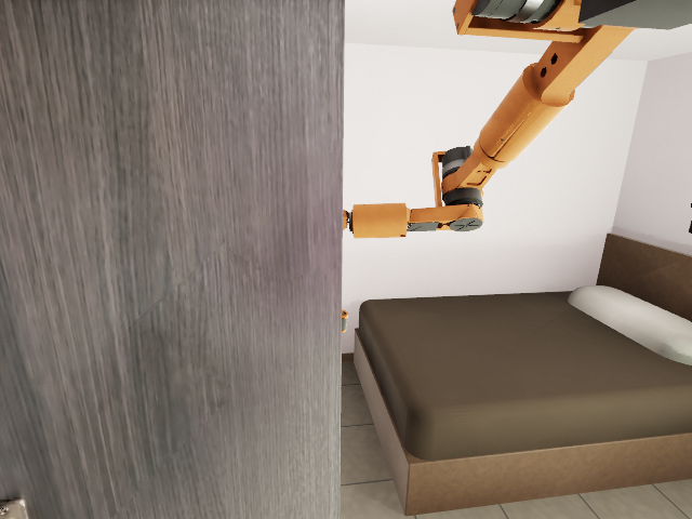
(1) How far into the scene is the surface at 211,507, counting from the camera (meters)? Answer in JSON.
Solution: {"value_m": 0.36}
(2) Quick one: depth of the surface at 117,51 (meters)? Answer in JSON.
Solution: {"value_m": 0.25}
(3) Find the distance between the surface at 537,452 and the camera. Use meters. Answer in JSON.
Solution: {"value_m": 1.76}
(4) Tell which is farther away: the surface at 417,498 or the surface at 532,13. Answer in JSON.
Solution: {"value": "surface at 417,498"}
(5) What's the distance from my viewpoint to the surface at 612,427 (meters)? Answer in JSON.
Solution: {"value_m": 1.80}
